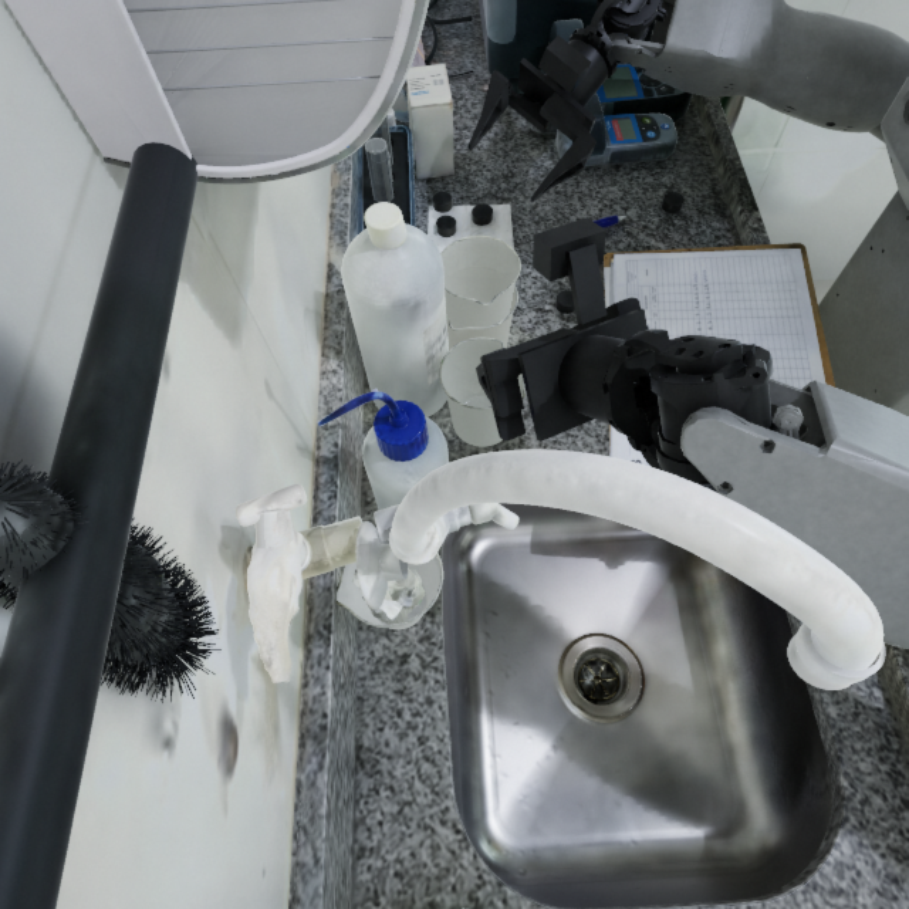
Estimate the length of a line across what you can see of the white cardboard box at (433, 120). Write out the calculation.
Real size: about 5.4 cm
Opposite edges: (409, 123), (452, 119)
Apparent size = sqrt((452 - 409)^2 + (123 - 119)^2) = 43 px
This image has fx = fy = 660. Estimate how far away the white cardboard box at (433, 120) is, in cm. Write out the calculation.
Distance from the camera = focal length * real size / apparent size = 660 * 5.4 / 43 = 82.9 cm
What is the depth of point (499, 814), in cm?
66.2
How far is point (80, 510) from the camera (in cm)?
18.4
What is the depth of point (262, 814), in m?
0.388
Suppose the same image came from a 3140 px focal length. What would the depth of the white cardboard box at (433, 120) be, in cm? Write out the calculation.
Distance from the camera = focal length * real size / apparent size = 3140 * 5.4 / 43 = 394.3 cm
